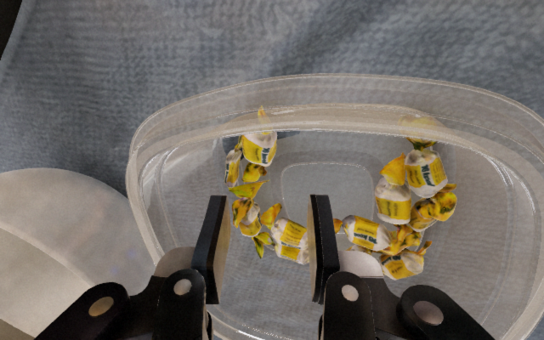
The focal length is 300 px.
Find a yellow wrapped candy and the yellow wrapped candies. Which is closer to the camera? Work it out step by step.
Yellow wrapped candy: pixel (256, 143), depth ≈ 15.2 cm
Yellow wrapped candies: pixel (402, 263), depth ≈ 17.8 cm
Depths: 15.2 < 17.8
Closer: yellow wrapped candy
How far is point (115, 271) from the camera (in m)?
0.17
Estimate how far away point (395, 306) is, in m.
0.08
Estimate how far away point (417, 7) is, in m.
0.11
